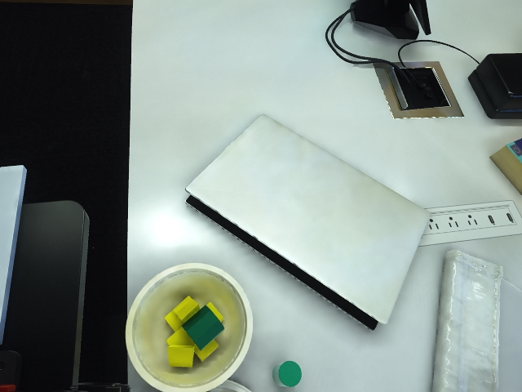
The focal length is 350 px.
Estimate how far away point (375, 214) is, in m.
0.577
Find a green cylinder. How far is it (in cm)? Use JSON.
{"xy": [289, 376], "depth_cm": 42.7}
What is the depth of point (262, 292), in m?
0.528
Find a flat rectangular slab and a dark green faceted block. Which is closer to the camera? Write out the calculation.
Flat rectangular slab: at (254, 177), depth: about 57.4 cm
Dark green faceted block: at (197, 327), depth: about 43.7 cm
Compare the depths: 43.7 < 57.4
Closer: dark green faceted block
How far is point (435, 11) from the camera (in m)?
0.901
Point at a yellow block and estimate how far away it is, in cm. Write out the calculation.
Location: (183, 352)
Opposite edges: (168, 355), (193, 356)
Span in pixels = sqrt((193 - 168)^2 + (356 - 355)^2) = 25 px
Real span: about 3.0 cm
Depth = focal length * real span / span in pixels = 350 * 3.0 / 25 = 42.0 cm
